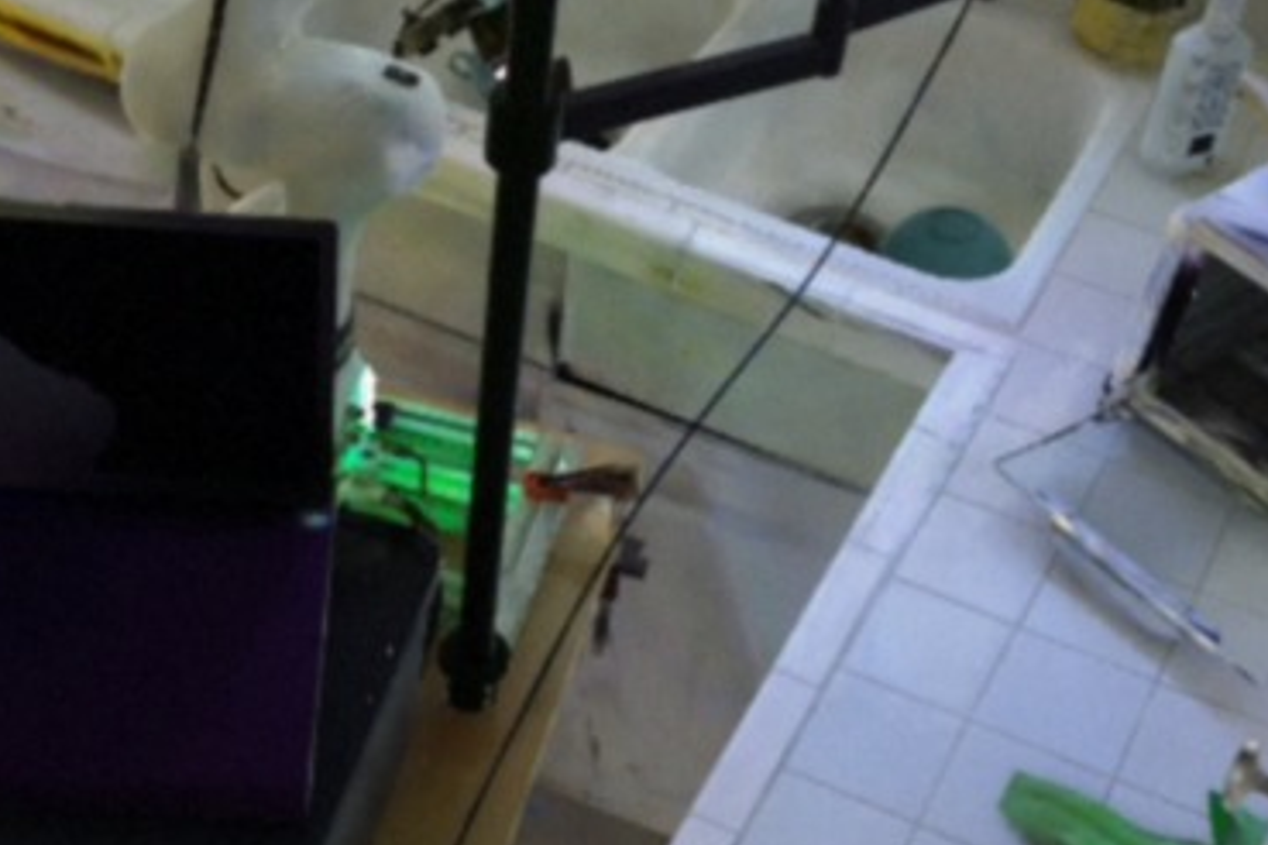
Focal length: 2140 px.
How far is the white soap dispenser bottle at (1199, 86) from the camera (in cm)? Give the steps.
True span ~ 14.0 cm
Opposite edges: (1173, 174), (1215, 35)
Apparent span = sqrt((1215 - 1173)**2 + (174 - 35)**2) = 145 px
Distance = focal length * true span / apparent span = 2140 * 14.0 / 145 = 206.6 cm
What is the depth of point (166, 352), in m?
1.45
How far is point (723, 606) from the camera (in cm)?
221.8
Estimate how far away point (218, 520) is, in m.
1.55
